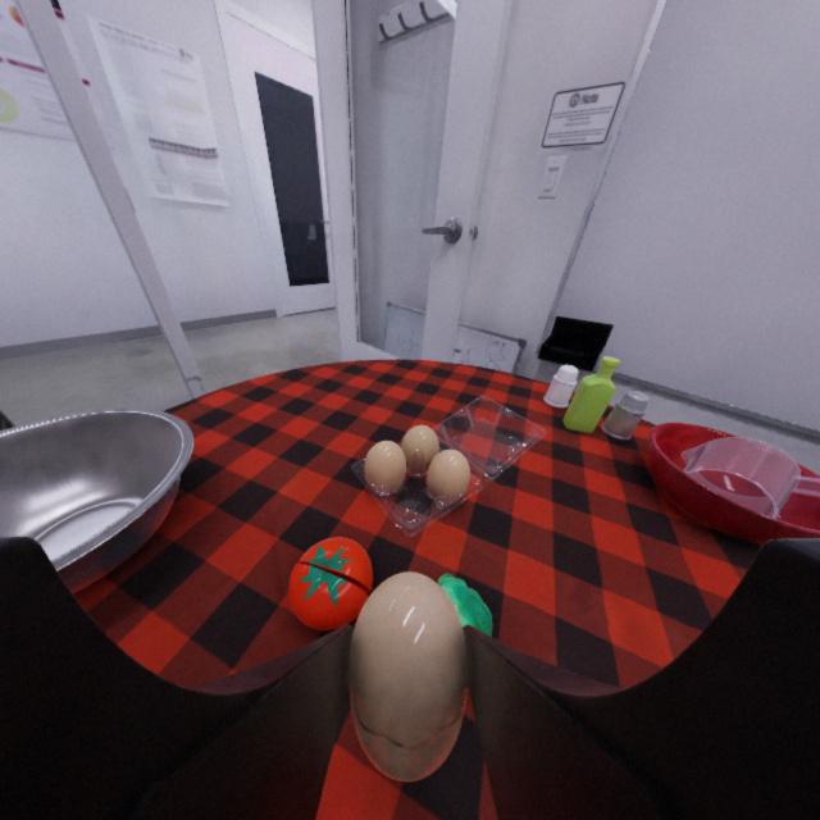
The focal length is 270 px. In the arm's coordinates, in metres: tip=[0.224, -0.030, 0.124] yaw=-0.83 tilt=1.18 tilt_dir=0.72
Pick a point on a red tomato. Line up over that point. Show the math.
Red tomato: pixel (322, 593)
Spot straight below the gripper: (401, 662)
Gap right in the image ≈ -0.052 m
Gap up in the image ≈ 0.044 m
Image right, in the arm's axes = (cos(yaw), sin(yaw)) = (cos(-0.83), sin(-0.83)) = (0.675, -0.738)
Image up, in the arm's axes = (-sin(yaw), cos(yaw)) = (0.738, 0.675)
Move = gap right × image right + gap up × image up = -0.052 × (0.675, -0.738) + 0.044 × (0.738, 0.675) = (-0.003, 0.068) m
New position = tip + move = (0.224, -0.030) + (-0.003, 0.068) = (0.221, 0.038) m
Length of the move = √((-0.003)² + 0.068²) = 0.068 m
Lined up before the move (within 0.02 m)? 0.068 ≥ 0.02, so no
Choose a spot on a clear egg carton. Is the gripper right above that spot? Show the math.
Clear egg carton: pixel (495, 449)
Spot straight below the gripper: (401, 662)
Gap right in the image ≈ 0.121 m
Gap up in the image ≈ 0.228 m
Image right, in the arm's axes = (cos(yaw), sin(yaw)) = (cos(-0.83), sin(-0.83)) = (0.675, -0.738)
Image up, in the arm's axes = (-sin(yaw), cos(yaw)) = (0.738, 0.675)
Move = gap right × image right + gap up × image up = 0.121 × (0.675, -0.738) + 0.228 × (0.738, 0.675) = (0.250, 0.065) m
New position = tip + move = (0.224, -0.030) + (0.250, 0.065) = (0.474, 0.035) m
Length of the move = √(0.250² + 0.065²) = 0.258 m
Lined up (within 0.02 m)? 0.258 ≥ 0.02, so no
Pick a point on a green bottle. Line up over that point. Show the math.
Green bottle: pixel (584, 413)
Spot straight below the gripper: (401, 662)
Gap right in the image ≈ 0.275 m
Gap up in the image ≈ 0.302 m
Image right, in the arm's axes = (cos(yaw), sin(yaw)) = (cos(-0.83), sin(-0.83)) = (0.675, -0.738)
Image up, in the arm's axes = (-sin(yaw), cos(yaw)) = (0.738, 0.675)
Move = gap right × image right + gap up × image up = 0.275 × (0.675, -0.738) + 0.302 × (0.738, 0.675) = (0.409, 0.001) m
New position = tip + move = (0.224, -0.030) + (0.409, 0.001) = (0.633, -0.029) m
Length of the move = √(0.409² + 0.001²) = 0.409 m
Lined up before the move (within 0.02 m)? 0.409 ≥ 0.02, so no
